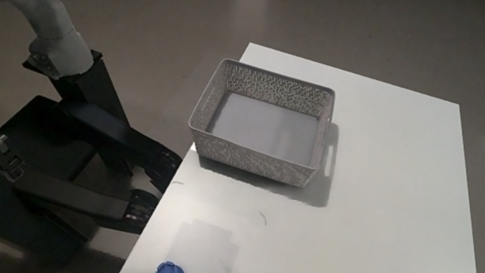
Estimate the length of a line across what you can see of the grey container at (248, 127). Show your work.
Physical size ≈ 29.9 cm
Opposite edges: (247, 170), (276, 72)
Apparent size = √((276 − 247)² + (170 − 72)²) = 102 px
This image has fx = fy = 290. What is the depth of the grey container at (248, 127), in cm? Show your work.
Depth = focal length × physical size / apparent size = 290 × 29.9 / 102 = 85.0 cm
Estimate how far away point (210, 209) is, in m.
0.716
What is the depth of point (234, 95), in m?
0.932
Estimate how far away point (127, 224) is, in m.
0.898
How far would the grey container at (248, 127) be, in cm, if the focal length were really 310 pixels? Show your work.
Depth = focal length × physical size / apparent size = 310 × 29.9 / 102 = 90.9 cm
